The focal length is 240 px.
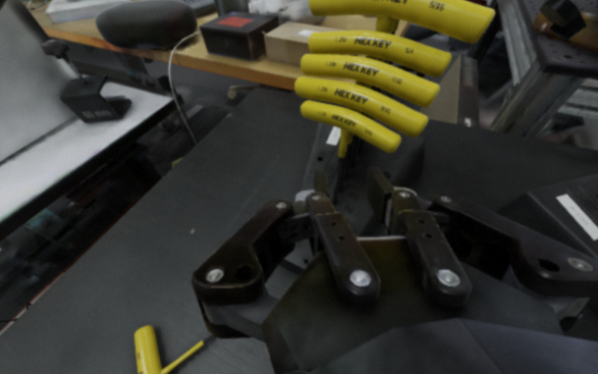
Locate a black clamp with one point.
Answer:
[90,103]

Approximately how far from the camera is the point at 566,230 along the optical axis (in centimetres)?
20.4

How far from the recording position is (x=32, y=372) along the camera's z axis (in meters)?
0.188

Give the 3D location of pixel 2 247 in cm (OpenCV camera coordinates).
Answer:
(-135.3, 27.7, 109.8)

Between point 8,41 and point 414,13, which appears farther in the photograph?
point 8,41

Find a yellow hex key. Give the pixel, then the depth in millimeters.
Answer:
(378,48), 167 millimeters

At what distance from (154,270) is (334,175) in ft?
0.679

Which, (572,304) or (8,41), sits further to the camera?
(8,41)

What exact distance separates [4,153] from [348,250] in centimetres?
71.3

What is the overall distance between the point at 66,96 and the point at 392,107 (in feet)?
2.125

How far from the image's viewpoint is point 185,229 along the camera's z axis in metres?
0.265

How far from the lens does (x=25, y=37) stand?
1.483 ft

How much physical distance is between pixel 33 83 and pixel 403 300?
0.736 m

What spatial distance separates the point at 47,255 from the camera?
1.065 meters

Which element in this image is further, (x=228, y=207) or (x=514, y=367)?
(x=228, y=207)

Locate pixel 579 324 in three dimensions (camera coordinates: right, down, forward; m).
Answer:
(0.230, 0.112, 0.195)

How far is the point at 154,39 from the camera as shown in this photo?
505 mm

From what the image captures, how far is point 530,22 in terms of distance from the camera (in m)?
0.411

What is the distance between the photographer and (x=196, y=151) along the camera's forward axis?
0.347 m
